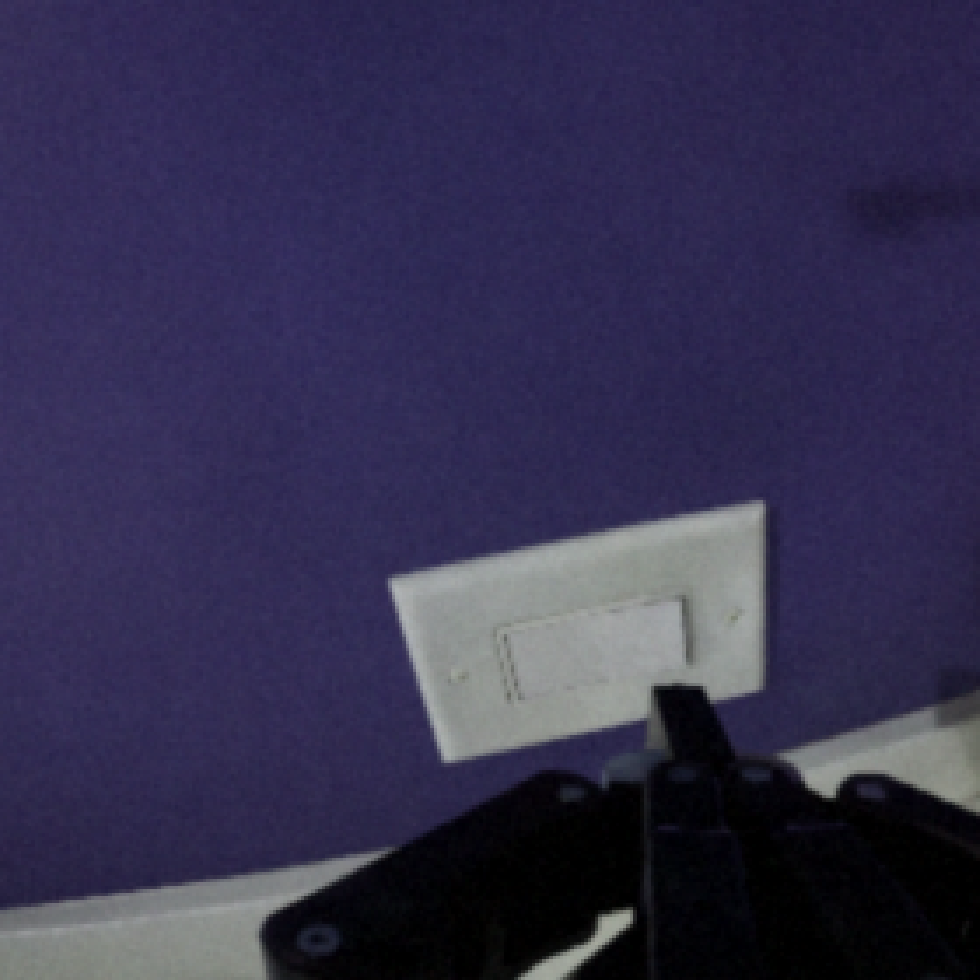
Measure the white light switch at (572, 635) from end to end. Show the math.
Actual span ≈ 12.2 cm
Edge pixels: (417, 670), (766, 593)
Span in pixels = √((766 − 417)² + (670 − 593)²) = 357 px
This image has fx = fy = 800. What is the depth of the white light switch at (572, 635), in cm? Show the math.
Distance = focal length × actual span ÷ span in pixels = 800 × 12.2 ÷ 357 = 27.3 cm
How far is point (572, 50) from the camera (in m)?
0.178
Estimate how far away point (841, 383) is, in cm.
24.5
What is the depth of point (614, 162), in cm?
19.7
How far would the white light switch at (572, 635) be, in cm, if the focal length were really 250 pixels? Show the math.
Distance = focal length × actual span ÷ span in pixels = 250 × 12.2 ÷ 357 = 8.5 cm
